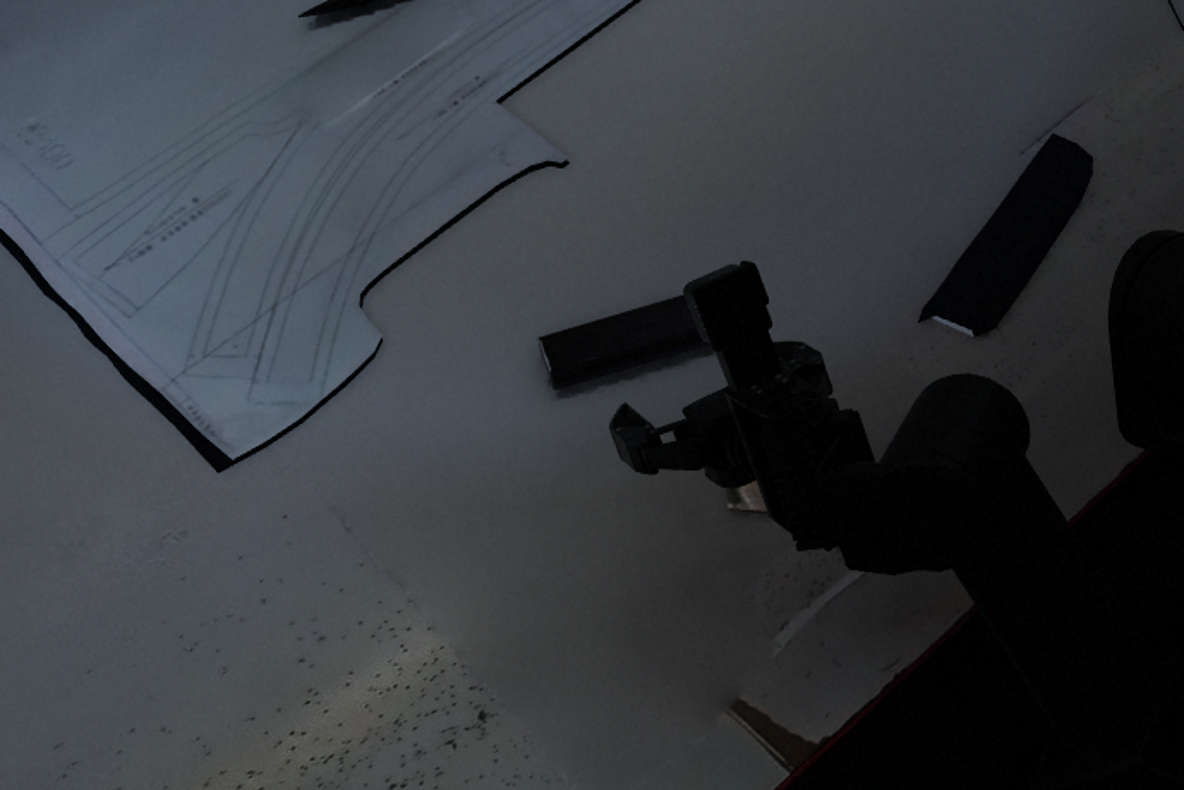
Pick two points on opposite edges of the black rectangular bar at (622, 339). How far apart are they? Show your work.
Physical span ~ 4.6 cm
Edge pixels: (615, 314), (630, 367)
Span in pixels = sqrt((630 - 615)**2 + (367 - 314)**2) = 55 px
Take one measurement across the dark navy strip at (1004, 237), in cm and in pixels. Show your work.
Physical span ~ 6.0 cm
Edge pixels: (985, 223), (1040, 264)
Span in pixels = sqrt((1040 - 985)**2 + (264 - 223)**2) = 69 px
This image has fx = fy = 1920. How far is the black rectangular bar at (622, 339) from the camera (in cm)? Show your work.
Depth = focal length * physical span / span in pixels = 1920 * 4.6 / 55 = 160.6 cm
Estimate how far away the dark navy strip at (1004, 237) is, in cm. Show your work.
Depth = focal length * physical span / span in pixels = 1920 * 6.0 / 69 = 167.0 cm
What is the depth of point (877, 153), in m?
1.67
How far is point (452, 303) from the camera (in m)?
1.63
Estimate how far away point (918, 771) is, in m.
2.24
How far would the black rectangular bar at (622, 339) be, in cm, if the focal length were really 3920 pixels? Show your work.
Depth = focal length * physical span / span in pixels = 3920 * 4.6 / 55 = 327.9 cm
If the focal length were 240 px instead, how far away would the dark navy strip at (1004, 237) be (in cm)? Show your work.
Depth = focal length * physical span / span in pixels = 240 * 6.0 / 69 = 20.9 cm
